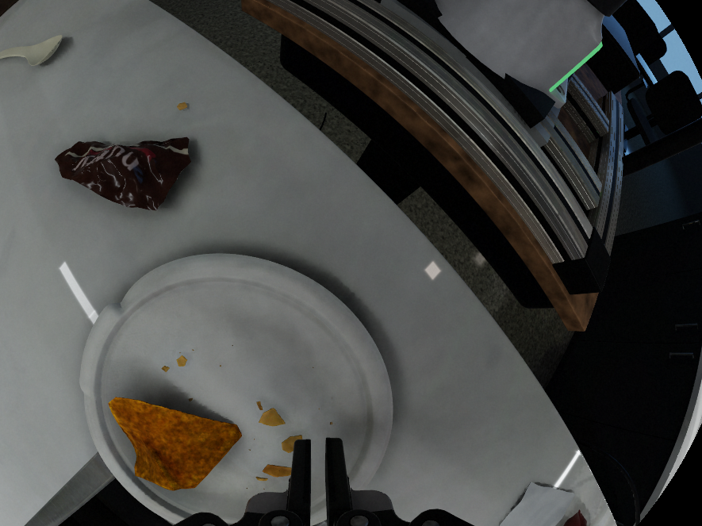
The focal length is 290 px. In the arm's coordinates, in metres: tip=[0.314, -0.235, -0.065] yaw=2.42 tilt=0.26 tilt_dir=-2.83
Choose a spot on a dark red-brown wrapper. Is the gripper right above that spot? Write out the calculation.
Dark red-brown wrapper: pixel (120, 169)
Going straight down, the gripper lands at: (310, 431)
Offset right in the image ≈ -0.091 m
Offset up in the image ≈ 0.121 m
Image right, in the arm's axes = (cos(yaw), sin(yaw)) = (cos(2.42), sin(2.42)) = (-0.751, 0.661)
Image up, in the arm's axes = (-sin(yaw), cos(yaw)) = (-0.661, -0.751)
Move = offset right * image right + offset up * image up = -0.091 * (-0.751, 0.661) + 0.121 * (-0.661, -0.751) = (-0.012, -0.151) m
Target = tip + move = (0.314, -0.235) + (-0.012, -0.151) = (0.302, -0.386) m
Distance to move = sqrt((-0.012)^2 + (-0.151)^2) = 0.151 m
Lined up (within 0.02 m)? 0.151 >= 0.02, so no
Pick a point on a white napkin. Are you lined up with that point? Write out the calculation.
White napkin: pixel (535, 497)
Going straight down, the gripper lands at: (310, 431)
Offset right in the image ≈ 0.183 m
Offset up in the image ≈ -0.112 m
Image right, in the arm's axes = (cos(yaw), sin(yaw)) = (cos(2.42), sin(2.42)) = (-0.751, 0.661)
Image up, in the arm's axes = (-sin(yaw), cos(yaw)) = (-0.661, -0.751)
Move = offset right * image right + offset up * image up = 0.183 * (-0.751, 0.661) + (-0.112) * (-0.661, -0.751) = (-0.063, 0.205) m
Target = tip + move = (0.314, -0.235) + (-0.063, 0.205) = (0.251, -0.030) m
Distance to move = sqrt((-0.063)^2 + 0.205^2) = 0.214 m
Lined up (within 0.02 m)? 0.214 >= 0.02, so no
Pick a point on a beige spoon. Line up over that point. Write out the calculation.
Beige spoon: pixel (53, 51)
Going straight down, the gripper lands at: (310, 431)
Offset right in the image ≈ -0.211 m
Offset up in the image ≈ 0.244 m
Image right, in the arm's axes = (cos(yaw), sin(yaw)) = (cos(2.42), sin(2.42)) = (-0.751, 0.661)
Image up, in the arm's axes = (-sin(yaw), cos(yaw)) = (-0.661, -0.751)
Move = offset right * image right + offset up * image up = -0.211 * (-0.751, 0.661) + 0.244 * (-0.661, -0.751) = (-0.003, -0.323) m
Target = tip + move = (0.314, -0.235) + (-0.003, -0.323) = (0.311, -0.558) m
Distance to move = sqrt((-0.003)^2 + (-0.323)^2) = 0.323 m
Already lined up (within 0.02 m)? 0.323 >= 0.02, so no
